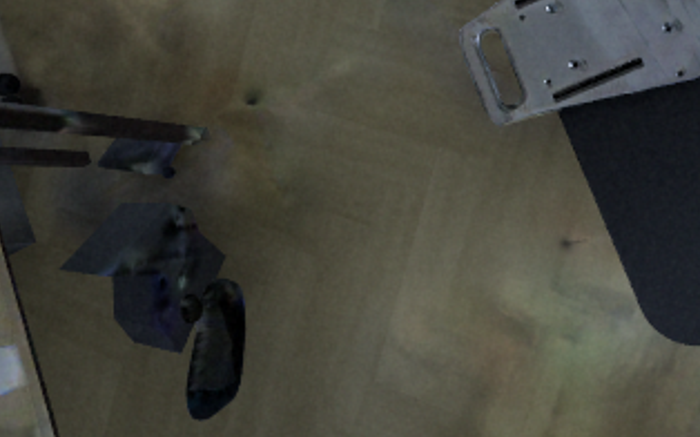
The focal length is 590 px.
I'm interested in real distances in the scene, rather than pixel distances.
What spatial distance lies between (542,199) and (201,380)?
795 mm

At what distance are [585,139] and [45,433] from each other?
90.6 centimetres

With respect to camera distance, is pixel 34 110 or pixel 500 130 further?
pixel 500 130

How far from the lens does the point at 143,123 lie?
145.9 cm

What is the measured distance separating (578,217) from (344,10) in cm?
78.0

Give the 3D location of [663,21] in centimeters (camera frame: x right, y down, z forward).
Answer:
(31.9, -20.0, 55.0)

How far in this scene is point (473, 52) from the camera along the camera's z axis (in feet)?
2.071

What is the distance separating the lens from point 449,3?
1.385 meters

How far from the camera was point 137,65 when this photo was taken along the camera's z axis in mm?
1759

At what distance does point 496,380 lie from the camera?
140.4 centimetres

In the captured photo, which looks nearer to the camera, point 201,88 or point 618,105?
point 618,105

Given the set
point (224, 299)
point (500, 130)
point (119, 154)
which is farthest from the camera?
point (119, 154)

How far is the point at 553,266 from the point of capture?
133.1 centimetres

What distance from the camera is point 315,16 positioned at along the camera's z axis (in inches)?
60.17

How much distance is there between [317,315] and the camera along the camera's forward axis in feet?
5.188

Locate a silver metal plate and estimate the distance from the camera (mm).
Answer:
(618, 12), 567 mm

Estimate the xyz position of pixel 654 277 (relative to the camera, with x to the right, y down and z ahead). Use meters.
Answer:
(0.317, 0.061, 0.591)

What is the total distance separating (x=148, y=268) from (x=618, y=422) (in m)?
1.070
